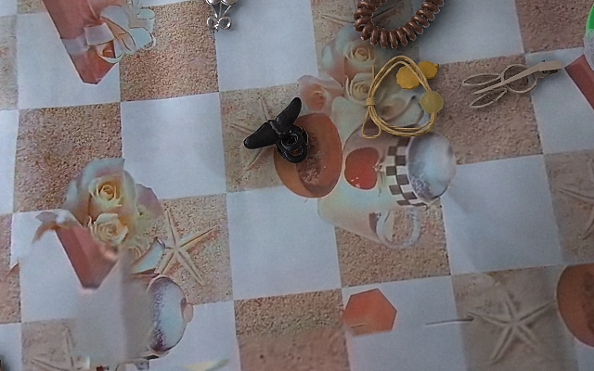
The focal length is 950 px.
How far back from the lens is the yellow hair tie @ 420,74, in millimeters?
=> 594mm
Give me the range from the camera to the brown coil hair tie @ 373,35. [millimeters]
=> 596mm
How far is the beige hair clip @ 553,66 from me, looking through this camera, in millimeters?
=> 586mm
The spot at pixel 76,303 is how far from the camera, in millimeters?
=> 580mm
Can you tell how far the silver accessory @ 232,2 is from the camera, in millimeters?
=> 625mm
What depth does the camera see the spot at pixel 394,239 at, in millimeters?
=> 570mm
